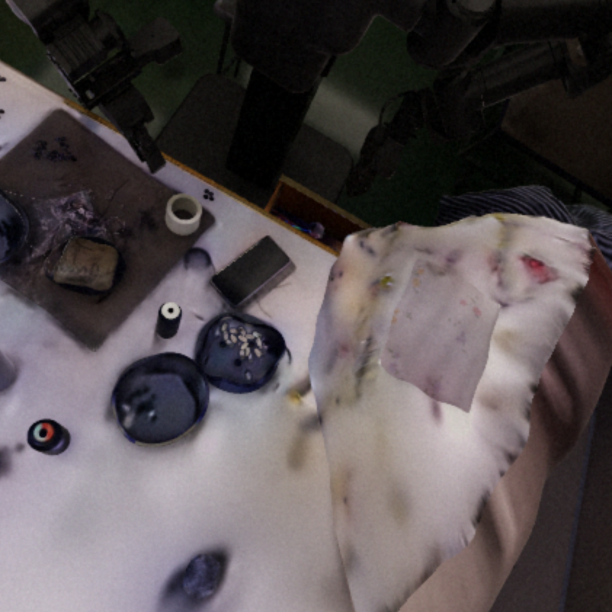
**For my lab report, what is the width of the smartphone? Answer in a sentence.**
It measures about 7.7cm.

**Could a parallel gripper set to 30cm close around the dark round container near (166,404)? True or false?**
True.

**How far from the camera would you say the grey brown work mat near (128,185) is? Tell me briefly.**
Approximately 99.1cm.

